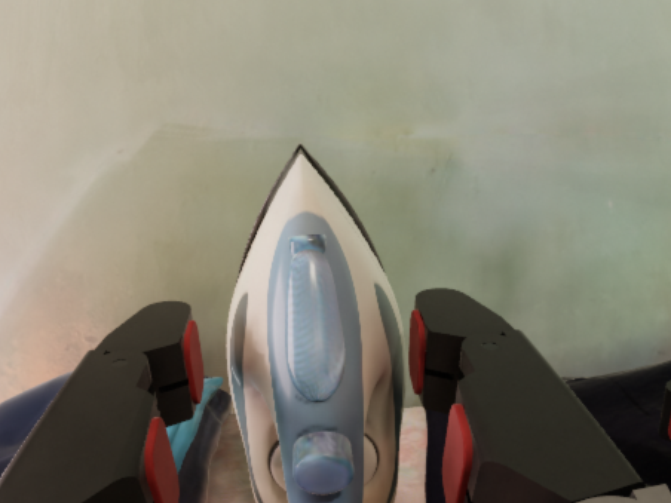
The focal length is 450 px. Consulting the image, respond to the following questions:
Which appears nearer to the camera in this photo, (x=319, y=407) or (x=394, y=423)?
(x=319, y=407)

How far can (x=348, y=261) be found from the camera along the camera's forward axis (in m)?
0.177

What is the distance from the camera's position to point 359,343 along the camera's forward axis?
0.164m

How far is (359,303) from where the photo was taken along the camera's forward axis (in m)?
0.174

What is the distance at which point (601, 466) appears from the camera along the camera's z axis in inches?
3.56

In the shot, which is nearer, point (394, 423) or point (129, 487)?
point (129, 487)

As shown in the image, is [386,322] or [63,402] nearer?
[63,402]

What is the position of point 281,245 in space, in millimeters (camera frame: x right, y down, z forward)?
(-21, -2, 171)

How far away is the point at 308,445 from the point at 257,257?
8.6 centimetres

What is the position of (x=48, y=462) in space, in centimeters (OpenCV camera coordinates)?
(-7.3, 5.7, 9.3)

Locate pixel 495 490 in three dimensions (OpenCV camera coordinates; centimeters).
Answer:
(4.2, 6.2, 10.1)

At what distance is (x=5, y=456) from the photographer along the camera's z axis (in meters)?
0.244

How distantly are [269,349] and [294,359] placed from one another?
17 mm

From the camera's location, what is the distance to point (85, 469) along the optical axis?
9.4 centimetres

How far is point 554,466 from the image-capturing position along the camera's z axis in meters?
0.094

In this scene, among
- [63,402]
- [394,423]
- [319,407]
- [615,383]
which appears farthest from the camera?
[615,383]

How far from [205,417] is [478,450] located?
335mm

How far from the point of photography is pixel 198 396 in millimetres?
182

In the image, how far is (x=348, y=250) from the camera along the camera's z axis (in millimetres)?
183

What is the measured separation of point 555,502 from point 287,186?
163 millimetres

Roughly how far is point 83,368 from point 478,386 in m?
0.134

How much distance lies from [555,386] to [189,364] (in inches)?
5.37

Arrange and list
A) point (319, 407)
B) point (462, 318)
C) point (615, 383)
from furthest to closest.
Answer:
point (615, 383), point (462, 318), point (319, 407)
